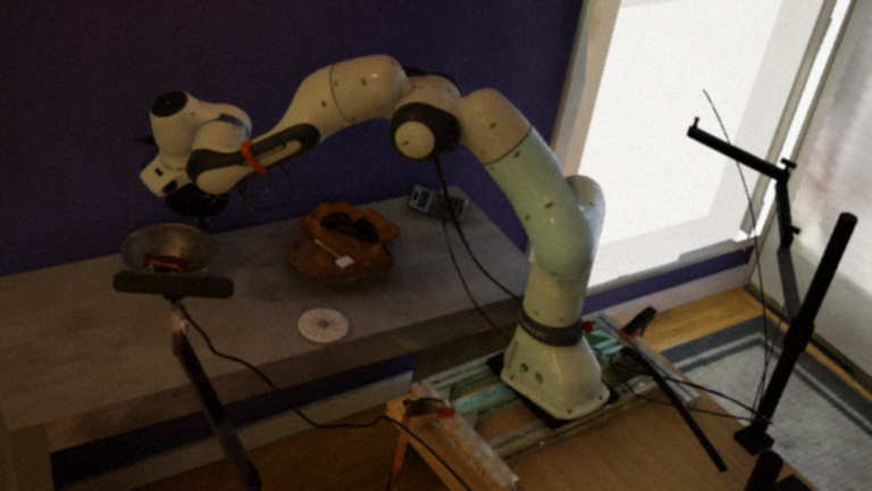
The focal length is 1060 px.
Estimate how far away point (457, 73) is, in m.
2.58
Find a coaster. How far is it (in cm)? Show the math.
Location: (324, 323)
Edge pixels: (298, 325), (348, 325)
Span in the image = 348 - 298 = 50 px
Actual span ≈ 10.4 cm
Distance from the camera = focal length * actual span / span in the image = 1060 * 10.4 / 50 = 220.5 cm
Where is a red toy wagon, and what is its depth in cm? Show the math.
Location: (153, 265)
Edge pixels: (145, 268), (188, 260)
Span in the image = sqrt((188 - 145)^2 + (268 - 260)^2) = 44 px
Actual span ≈ 9.2 cm
Distance from the camera = focal length * actual span / span in the image = 1060 * 9.2 / 44 = 221.6 cm
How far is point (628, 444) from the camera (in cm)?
202.5
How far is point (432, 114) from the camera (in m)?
1.76
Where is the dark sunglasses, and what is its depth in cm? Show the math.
Location: (332, 219)
Edge pixels: (325, 216), (377, 233)
Span in the image = sqrt((377 - 325)^2 + (233 - 216)^2) = 55 px
Actual span ≈ 12.5 cm
Distance from the camera = focal length * actual span / span in the image = 1060 * 12.5 / 55 = 240.9 cm
